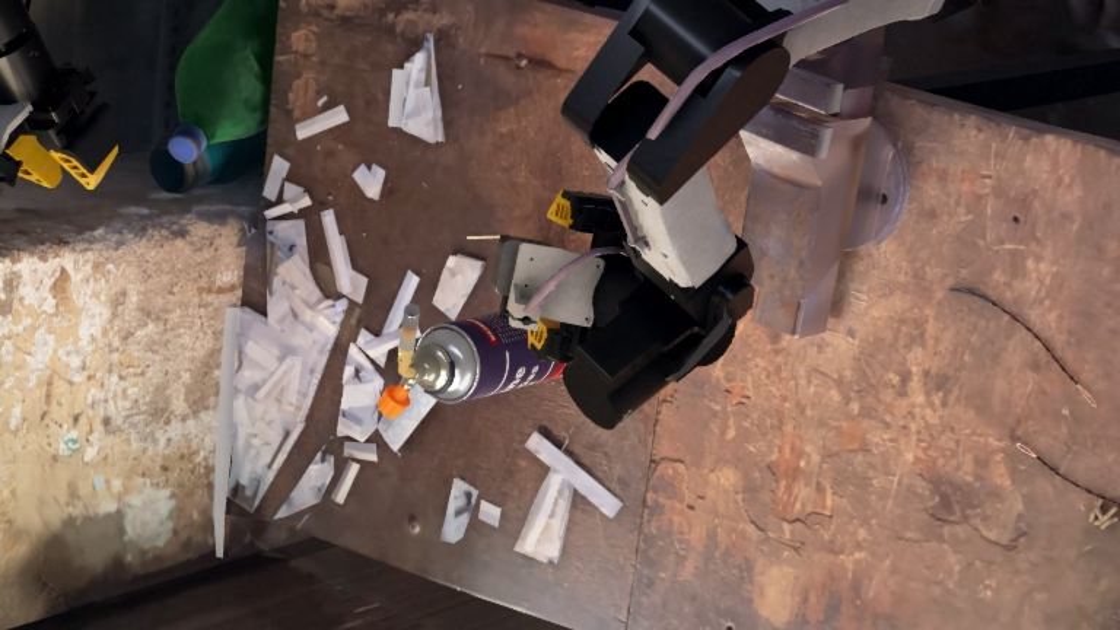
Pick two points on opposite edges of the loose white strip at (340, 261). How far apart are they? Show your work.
Real size: about 7.4 cm
Opposite edges: (329, 210), (347, 292)
Size in the image = sqrt((347 - 329)^2 + (292 - 210)^2) = 84 px
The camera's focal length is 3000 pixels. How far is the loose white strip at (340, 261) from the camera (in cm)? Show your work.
Distance = focal length * real size / size in the image = 3000 * 7.4 / 84 = 264.3 cm
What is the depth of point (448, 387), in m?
2.327
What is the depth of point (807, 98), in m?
2.159
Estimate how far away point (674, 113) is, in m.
1.872
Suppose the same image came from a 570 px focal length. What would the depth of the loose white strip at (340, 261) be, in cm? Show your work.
Distance = focal length * real size / size in the image = 570 * 7.4 / 84 = 50.2 cm
